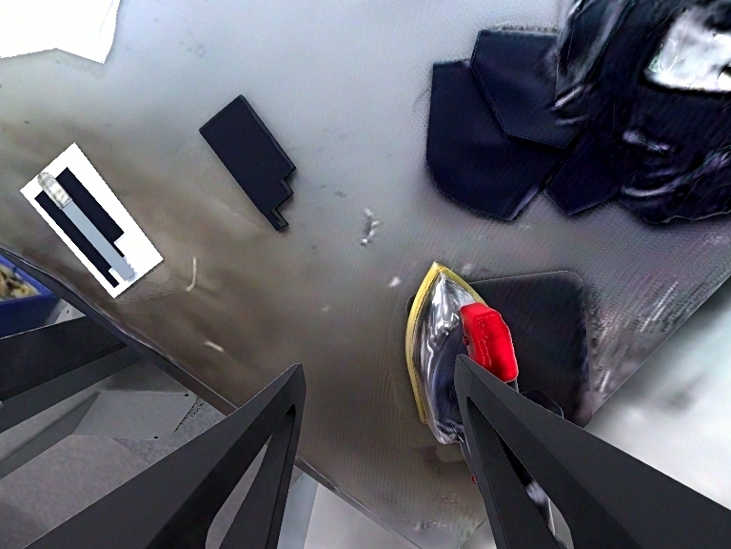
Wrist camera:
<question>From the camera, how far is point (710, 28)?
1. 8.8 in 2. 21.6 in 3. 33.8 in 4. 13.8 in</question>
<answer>1. 8.8 in</answer>
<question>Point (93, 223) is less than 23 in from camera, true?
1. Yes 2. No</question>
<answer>1. Yes</answer>
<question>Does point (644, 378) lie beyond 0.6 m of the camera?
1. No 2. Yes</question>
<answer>1. No</answer>
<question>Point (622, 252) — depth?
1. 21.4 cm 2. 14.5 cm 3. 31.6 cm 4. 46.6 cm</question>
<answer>3. 31.6 cm</answer>
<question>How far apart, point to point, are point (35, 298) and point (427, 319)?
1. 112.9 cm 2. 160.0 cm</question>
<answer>2. 160.0 cm</answer>
